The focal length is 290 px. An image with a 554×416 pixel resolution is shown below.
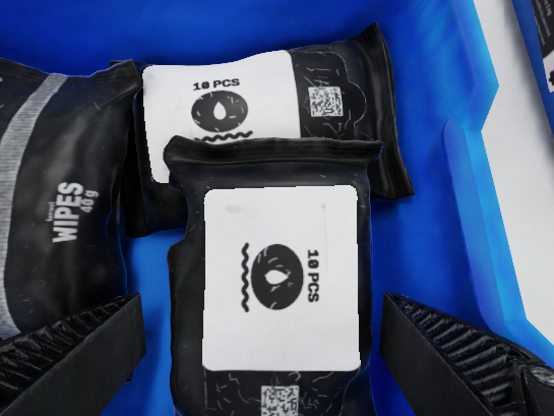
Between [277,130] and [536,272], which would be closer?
[277,130]

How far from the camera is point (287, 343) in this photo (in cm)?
10.0

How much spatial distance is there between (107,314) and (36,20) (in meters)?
0.128

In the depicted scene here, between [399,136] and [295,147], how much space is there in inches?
1.94

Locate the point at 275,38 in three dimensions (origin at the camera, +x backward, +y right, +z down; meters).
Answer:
(-0.145, 0.000, -0.082)

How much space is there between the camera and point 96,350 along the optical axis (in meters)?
0.083

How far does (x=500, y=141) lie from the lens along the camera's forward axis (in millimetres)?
206

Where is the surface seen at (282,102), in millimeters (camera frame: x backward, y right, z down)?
(-126, 2, -45)

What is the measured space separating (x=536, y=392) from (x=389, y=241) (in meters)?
0.077

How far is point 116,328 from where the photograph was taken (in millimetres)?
93

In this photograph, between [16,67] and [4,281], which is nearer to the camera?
[4,281]

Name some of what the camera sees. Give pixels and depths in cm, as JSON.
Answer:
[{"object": "black packet", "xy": [291, 231], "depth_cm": 10.4}]

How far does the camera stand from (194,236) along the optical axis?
0.109m

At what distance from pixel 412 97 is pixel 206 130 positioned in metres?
0.089

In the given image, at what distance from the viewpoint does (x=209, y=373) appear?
0.328 ft

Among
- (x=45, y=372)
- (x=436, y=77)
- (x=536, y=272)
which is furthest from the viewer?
(x=536, y=272)

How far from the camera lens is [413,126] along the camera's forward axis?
0.125 metres

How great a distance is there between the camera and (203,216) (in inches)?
4.22
